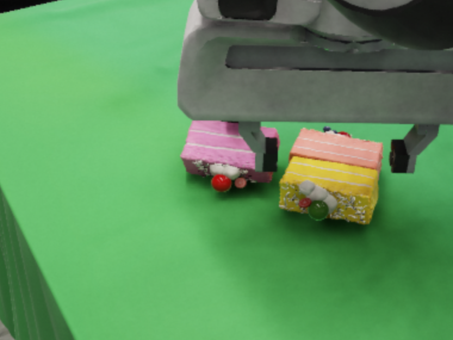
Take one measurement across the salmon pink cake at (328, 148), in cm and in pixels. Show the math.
Actual size: about 6.5 cm
Edges: (294, 142), (382, 158)
Apparent size = sqrt((382 - 294)^2 + (158 - 142)^2) = 89 px
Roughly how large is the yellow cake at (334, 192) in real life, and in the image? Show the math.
Actual size: about 6.9 cm
Edges: (280, 184), (377, 199)
Apparent size = sqrt((377 - 280)^2 + (199 - 184)^2) = 98 px
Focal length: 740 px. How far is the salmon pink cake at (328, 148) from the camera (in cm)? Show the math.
Distance = focal length * actual size / apparent size = 740 * 6.5 / 89 = 54.0 cm
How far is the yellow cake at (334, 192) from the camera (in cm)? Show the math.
Distance = focal length * actual size / apparent size = 740 * 6.9 / 98 = 52.1 cm
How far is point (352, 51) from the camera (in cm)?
41.6
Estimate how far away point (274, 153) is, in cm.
47.8
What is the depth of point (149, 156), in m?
0.564
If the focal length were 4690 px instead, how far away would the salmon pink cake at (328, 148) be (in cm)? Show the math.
Distance = focal length * actual size / apparent size = 4690 * 6.5 / 89 = 342.5 cm
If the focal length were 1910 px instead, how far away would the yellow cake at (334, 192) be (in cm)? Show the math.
Distance = focal length * actual size / apparent size = 1910 * 6.9 / 98 = 134.5 cm
